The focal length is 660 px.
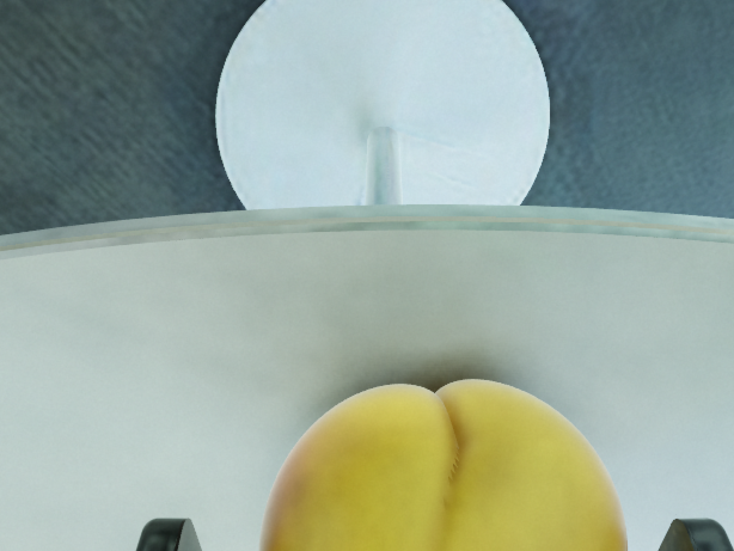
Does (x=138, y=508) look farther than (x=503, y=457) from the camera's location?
Yes

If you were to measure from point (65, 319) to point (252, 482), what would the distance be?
0.182 ft

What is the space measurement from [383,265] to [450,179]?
1.191 meters

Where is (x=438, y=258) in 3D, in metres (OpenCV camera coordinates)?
(0.012, -0.003, 0.110)

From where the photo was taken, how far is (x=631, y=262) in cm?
11.0

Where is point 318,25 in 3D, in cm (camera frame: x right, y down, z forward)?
(-7.9, -40.7, 112.0)

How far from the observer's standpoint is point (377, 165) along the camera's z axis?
1093mm

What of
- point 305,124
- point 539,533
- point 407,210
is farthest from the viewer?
point 305,124

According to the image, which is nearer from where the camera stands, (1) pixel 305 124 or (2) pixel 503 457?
(2) pixel 503 457

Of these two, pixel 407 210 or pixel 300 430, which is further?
pixel 300 430

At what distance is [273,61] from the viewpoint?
45.42 inches

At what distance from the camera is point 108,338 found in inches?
4.77

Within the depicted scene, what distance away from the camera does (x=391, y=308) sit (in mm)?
117

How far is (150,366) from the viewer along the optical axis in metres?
0.125

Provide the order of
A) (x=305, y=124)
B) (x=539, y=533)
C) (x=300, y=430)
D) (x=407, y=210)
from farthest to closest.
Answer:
1. (x=305, y=124)
2. (x=300, y=430)
3. (x=407, y=210)
4. (x=539, y=533)

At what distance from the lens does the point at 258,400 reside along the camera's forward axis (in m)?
0.131

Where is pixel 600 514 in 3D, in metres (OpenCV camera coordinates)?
(0.034, 0.035, 0.094)

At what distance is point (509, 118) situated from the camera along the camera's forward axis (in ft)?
3.962

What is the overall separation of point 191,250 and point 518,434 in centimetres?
6.0

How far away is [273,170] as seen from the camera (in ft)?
4.168

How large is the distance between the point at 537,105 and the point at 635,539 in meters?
1.122

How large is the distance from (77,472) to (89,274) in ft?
0.187
